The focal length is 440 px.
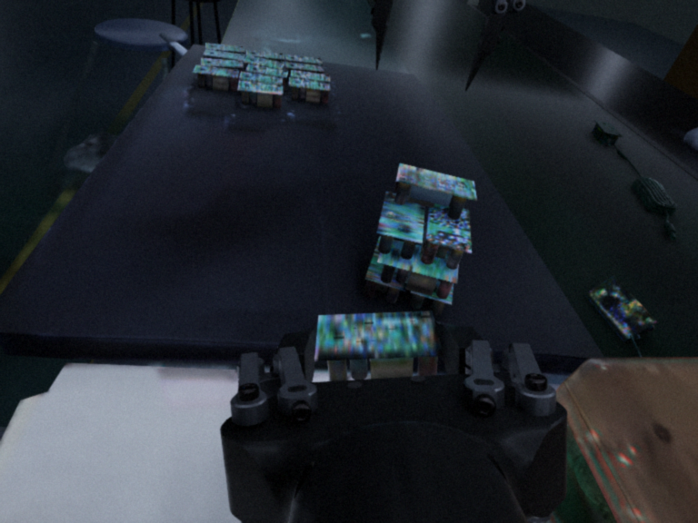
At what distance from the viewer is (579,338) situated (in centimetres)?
37.1

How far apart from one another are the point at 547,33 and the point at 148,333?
169.8 centimetres

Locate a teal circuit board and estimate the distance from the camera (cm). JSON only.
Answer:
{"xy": [384, 330], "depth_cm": 22.4}

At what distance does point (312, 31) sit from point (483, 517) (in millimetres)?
1157

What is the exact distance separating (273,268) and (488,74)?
0.88 meters

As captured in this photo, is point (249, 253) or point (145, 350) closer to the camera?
point (145, 350)

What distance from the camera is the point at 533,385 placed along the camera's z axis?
0.379ft

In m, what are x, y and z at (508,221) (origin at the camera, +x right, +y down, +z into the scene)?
(0.179, -0.045, 0.496)

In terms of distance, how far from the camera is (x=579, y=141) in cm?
79.1

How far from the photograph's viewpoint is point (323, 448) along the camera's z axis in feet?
0.31

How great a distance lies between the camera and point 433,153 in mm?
596

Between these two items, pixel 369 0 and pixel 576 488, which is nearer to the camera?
pixel 576 488

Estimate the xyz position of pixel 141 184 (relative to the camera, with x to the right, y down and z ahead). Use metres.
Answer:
(-0.205, -0.076, 0.436)

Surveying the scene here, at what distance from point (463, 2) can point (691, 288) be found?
1.63 metres

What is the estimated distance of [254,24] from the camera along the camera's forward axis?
3.360ft

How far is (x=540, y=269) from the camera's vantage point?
0.44 m

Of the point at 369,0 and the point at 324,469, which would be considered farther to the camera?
the point at 369,0

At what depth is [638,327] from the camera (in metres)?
0.41
